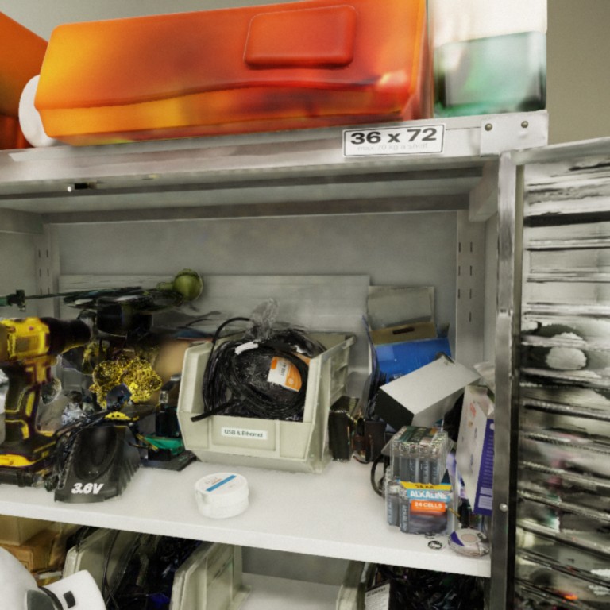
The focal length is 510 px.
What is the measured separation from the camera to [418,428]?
0.62 meters

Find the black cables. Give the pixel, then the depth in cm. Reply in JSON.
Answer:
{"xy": [210, 386], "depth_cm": 78.0}

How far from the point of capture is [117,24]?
0.50 metres

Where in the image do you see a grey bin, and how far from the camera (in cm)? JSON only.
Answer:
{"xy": [265, 445], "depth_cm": 69.1}

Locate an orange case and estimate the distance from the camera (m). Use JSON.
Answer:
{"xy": [342, 85], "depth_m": 0.438}

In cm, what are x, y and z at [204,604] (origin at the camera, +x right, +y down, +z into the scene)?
(-15.7, 46.9, 79.1)

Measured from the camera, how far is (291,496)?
0.66 meters

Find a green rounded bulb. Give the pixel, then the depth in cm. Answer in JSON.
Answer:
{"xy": [182, 282], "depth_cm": 93.8}

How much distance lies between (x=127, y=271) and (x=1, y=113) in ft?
1.60

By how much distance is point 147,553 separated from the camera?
888 mm

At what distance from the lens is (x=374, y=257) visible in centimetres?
91.4

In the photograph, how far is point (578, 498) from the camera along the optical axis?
42.8 cm

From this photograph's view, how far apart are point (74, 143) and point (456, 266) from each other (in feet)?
2.04

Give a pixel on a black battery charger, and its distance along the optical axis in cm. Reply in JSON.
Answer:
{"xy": [114, 461], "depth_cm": 66.9}

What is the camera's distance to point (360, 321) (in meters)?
0.92

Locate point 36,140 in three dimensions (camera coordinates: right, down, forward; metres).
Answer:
(-0.299, -0.183, 0.562)

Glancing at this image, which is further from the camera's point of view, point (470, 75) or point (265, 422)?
point (265, 422)

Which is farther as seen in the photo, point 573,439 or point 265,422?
point 265,422

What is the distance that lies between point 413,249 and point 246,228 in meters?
0.32

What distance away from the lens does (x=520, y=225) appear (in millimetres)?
442

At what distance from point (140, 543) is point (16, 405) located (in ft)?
1.24

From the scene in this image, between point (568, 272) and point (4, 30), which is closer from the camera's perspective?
point (568, 272)
